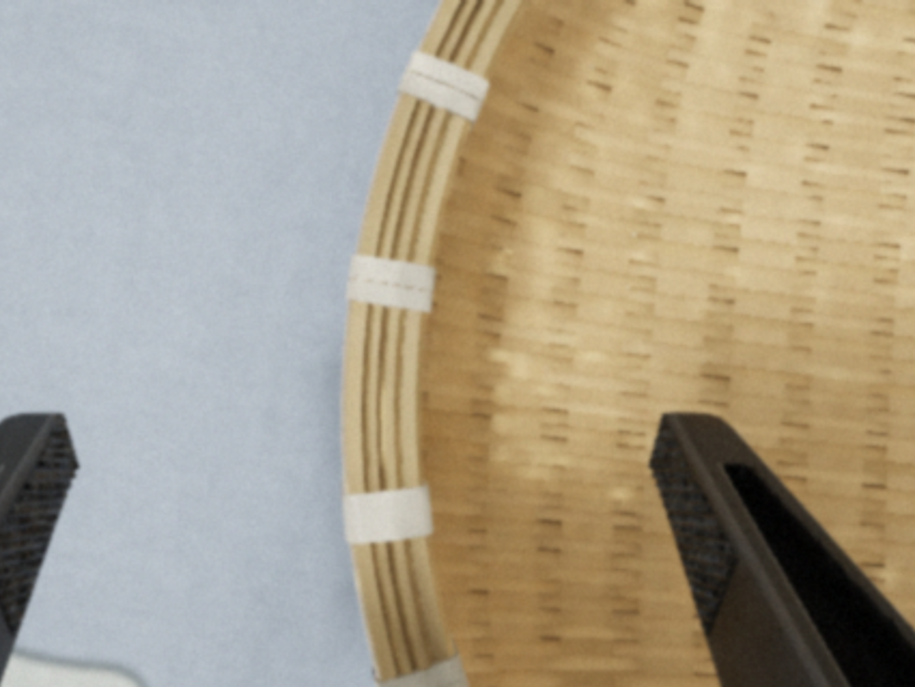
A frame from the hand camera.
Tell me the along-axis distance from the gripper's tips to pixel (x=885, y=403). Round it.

roughly 7 cm

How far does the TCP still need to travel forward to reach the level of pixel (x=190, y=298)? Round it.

roughly 9 cm

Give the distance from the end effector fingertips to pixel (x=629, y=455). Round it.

roughly 10 cm

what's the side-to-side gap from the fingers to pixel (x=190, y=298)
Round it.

5 cm left

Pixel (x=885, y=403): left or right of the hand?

right

